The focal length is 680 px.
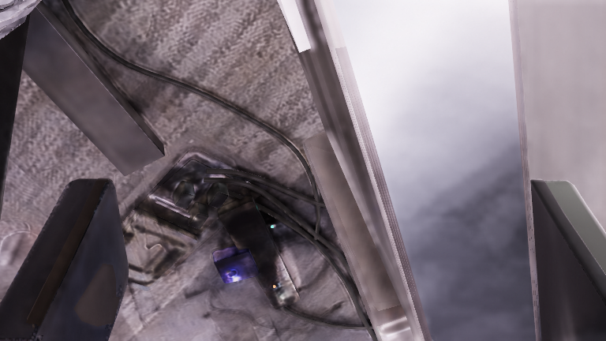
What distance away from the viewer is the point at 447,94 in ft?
0.211

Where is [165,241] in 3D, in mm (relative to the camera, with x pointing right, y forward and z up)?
(-223, 1110, -116)

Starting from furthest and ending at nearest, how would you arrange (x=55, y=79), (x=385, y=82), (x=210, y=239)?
(x=210, y=239), (x=55, y=79), (x=385, y=82)

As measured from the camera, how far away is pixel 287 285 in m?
1.244

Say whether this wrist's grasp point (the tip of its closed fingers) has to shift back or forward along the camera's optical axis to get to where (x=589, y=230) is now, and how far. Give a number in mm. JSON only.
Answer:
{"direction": "back", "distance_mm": 25}

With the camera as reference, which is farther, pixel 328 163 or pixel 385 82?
pixel 328 163

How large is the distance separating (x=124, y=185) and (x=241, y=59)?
0.897 ft

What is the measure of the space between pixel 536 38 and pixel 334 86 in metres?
0.102

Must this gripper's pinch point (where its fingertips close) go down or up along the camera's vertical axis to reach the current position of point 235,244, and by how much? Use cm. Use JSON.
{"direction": "down", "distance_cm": 11.7}

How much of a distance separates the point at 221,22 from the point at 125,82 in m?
0.153

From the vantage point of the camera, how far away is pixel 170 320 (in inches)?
49.95

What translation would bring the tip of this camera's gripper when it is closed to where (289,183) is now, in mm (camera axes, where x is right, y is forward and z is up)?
(-24, 986, -16)

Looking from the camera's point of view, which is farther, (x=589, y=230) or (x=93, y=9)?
(x=93, y=9)

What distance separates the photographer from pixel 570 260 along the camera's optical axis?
95 mm

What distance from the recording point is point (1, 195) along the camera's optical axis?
528mm

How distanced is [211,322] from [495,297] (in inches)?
49.53

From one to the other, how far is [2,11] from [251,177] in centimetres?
72.0

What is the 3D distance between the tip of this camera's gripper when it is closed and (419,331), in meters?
0.036

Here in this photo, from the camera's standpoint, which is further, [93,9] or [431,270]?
[93,9]

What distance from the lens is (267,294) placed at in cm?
124.9

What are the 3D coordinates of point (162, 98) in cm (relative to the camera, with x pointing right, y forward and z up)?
(-19.3, 94.5, 10.0)

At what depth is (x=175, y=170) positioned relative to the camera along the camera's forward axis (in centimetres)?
103.3

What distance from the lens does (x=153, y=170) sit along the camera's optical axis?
102.5 centimetres

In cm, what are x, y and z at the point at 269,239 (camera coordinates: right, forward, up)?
(-5.6, 115.2, -11.6)

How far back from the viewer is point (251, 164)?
41.81 inches

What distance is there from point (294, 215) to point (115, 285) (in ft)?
3.416

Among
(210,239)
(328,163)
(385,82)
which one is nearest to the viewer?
(385,82)
